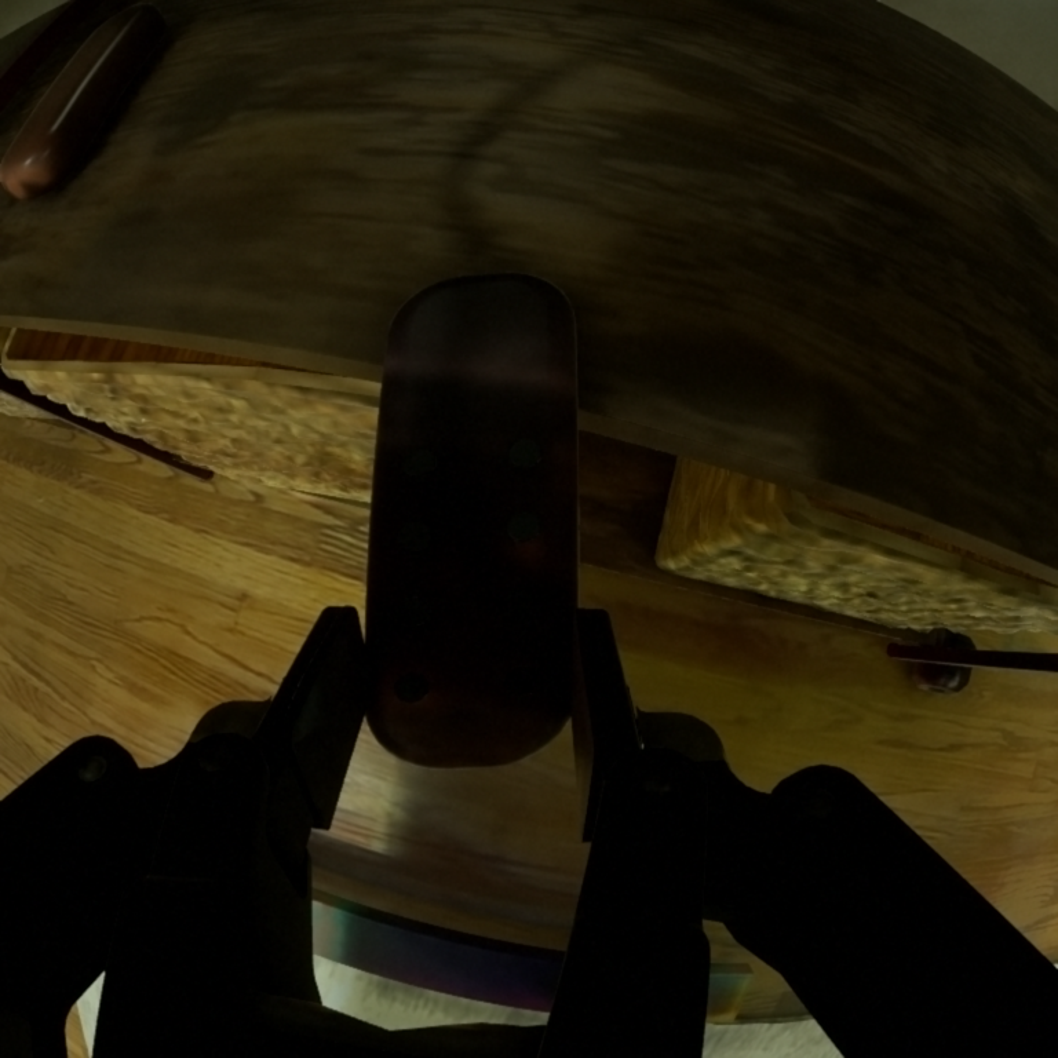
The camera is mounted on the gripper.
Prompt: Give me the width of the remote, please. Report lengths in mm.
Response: 41

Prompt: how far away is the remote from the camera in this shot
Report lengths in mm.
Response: 107

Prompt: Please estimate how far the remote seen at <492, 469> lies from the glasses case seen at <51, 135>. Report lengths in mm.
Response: 257

